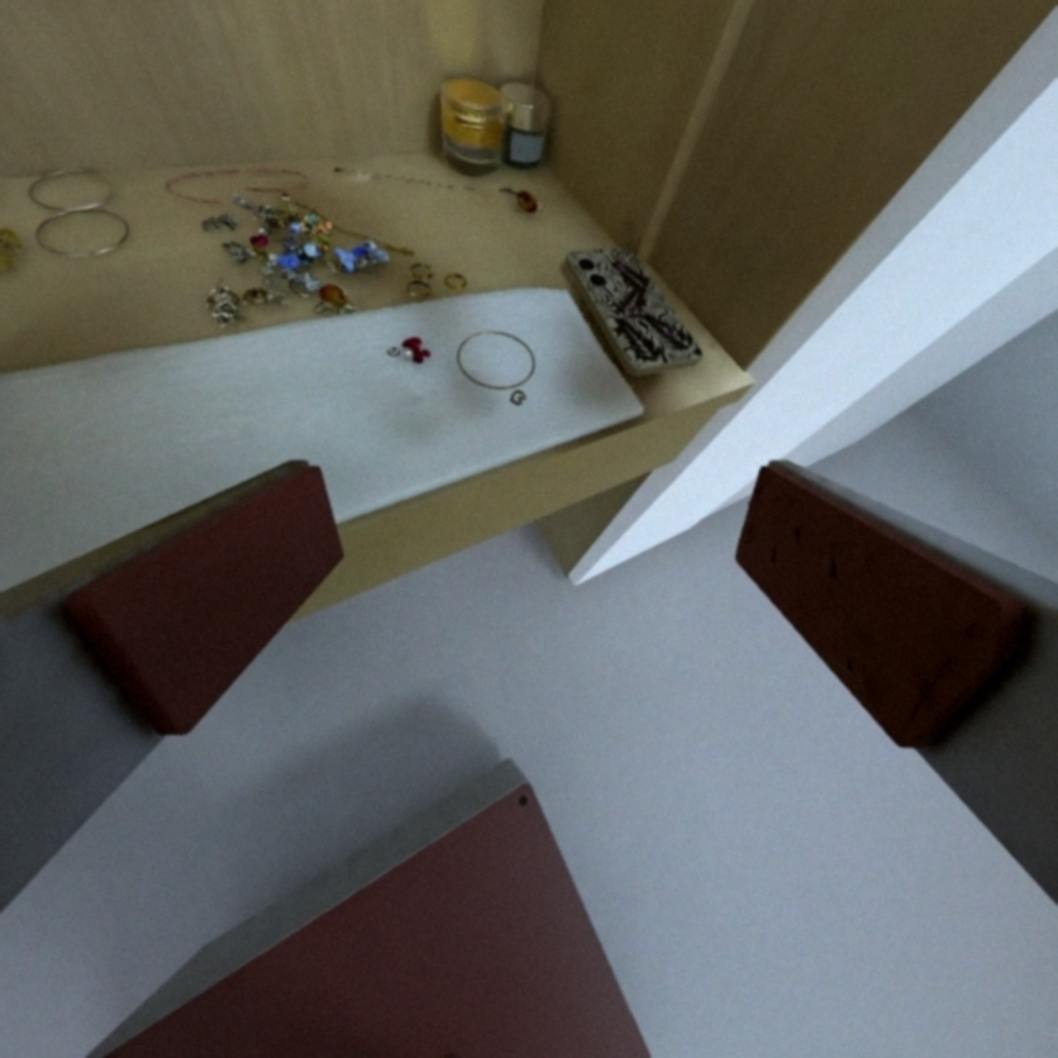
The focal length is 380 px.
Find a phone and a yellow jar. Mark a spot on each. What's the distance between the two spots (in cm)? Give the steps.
Phone: pixel (607, 291), depth ≈ 36.4 cm
Yellow jar: pixel (483, 152), depth ≈ 41.0 cm
Gap in the image plane ≈ 21.9 cm
Depth gap = 41.0 - 36.4 = 4.6 cm
Total distance = √(gap in the image plane² + depth gap²) = √(21.9² + 4.6²) = 22.4 cm
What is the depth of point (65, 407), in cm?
23.3
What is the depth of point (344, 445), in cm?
25.1
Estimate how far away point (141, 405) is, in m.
0.24
